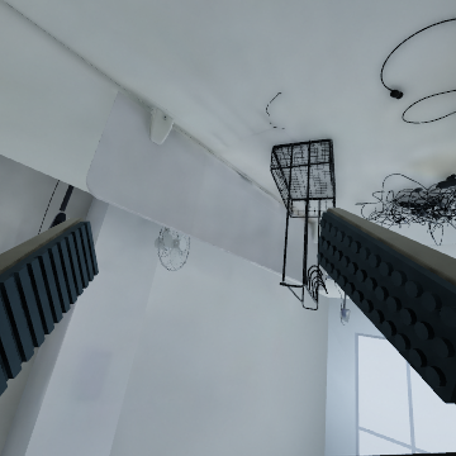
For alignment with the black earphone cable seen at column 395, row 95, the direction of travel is right.
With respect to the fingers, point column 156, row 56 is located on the left.
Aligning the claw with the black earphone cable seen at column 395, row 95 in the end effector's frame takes 28.1 cm to the right and 9.4 cm up.
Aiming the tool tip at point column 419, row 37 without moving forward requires 26.4 cm to the right and 15.3 cm up.
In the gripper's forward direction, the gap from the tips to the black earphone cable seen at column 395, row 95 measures 33.5 cm.
